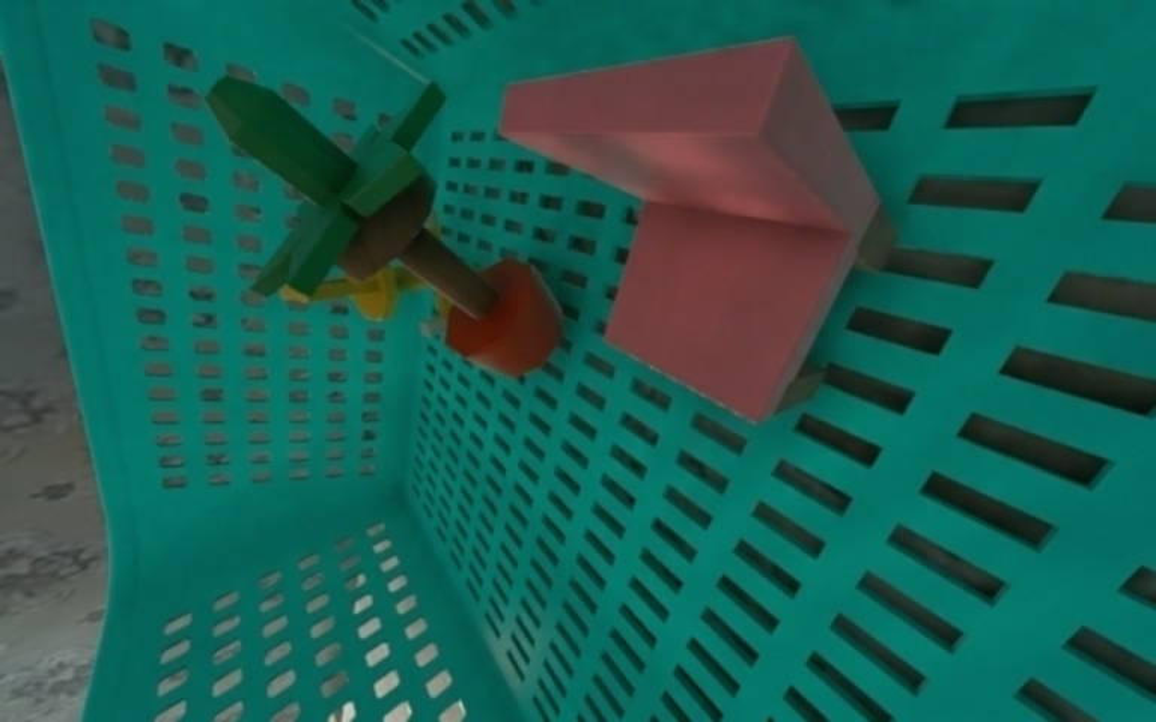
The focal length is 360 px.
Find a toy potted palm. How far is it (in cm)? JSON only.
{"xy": [345, 208], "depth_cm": 5.1}
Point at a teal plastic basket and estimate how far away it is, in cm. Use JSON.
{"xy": [461, 605], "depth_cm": 14.9}
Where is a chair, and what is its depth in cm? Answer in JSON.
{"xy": [709, 161], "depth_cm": 2.2}
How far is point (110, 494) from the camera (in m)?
0.14
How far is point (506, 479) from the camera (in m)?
0.12
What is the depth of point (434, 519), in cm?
16.7
